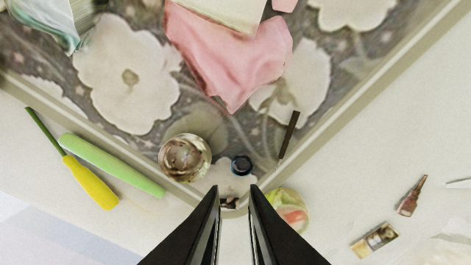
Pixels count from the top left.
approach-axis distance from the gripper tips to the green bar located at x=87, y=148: 49 millimeters
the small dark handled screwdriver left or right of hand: right
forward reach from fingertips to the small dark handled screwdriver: 50 millimeters
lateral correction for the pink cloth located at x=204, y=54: left
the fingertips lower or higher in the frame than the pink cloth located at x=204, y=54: lower
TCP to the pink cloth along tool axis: 54 millimeters
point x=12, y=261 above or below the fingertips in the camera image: below
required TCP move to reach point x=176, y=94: left 51 millimeters; up 55 millimeters; forward 61 millimeters
